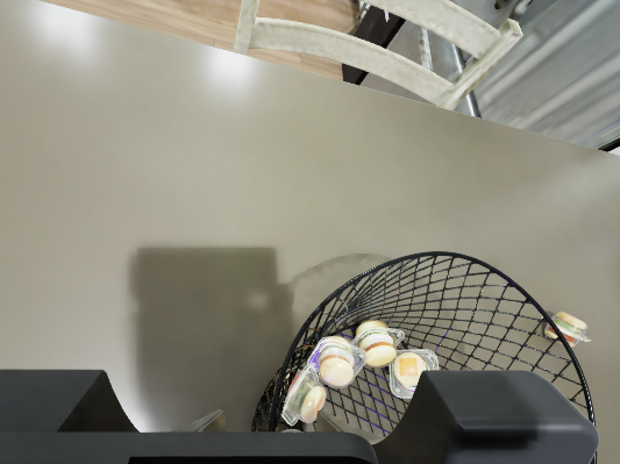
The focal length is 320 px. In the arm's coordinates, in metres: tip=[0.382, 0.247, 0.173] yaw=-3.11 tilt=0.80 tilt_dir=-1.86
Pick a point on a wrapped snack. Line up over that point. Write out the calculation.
Wrapped snack: at (335, 354)
Spot straight below the gripper: (235, 399)
Error right in the picture ~ 0.061 m
Error up in the picture ~ 0.029 m
Picture right, in the arm's axes = (cos(yaw), sin(yaw)) = (cos(-3.11), sin(-3.11)) = (-1.000, -0.032)
Picture up, in the arm's axes = (-sin(yaw), cos(yaw)) = (0.032, -1.000)
Move = error right * picture right + error up * picture up = 0.061 * (-1.000, -0.032) + 0.029 * (0.032, -1.000) = (-0.060, -0.031) m
Target = tip + move = (0.382, 0.247) + (-0.060, -0.031) = (0.322, 0.216) m
Length of the move = sqrt((-0.060)**2 + (-0.031)**2) = 0.068 m
Lined up before moving (within 0.02 m)? 0.068 >= 0.02, so no
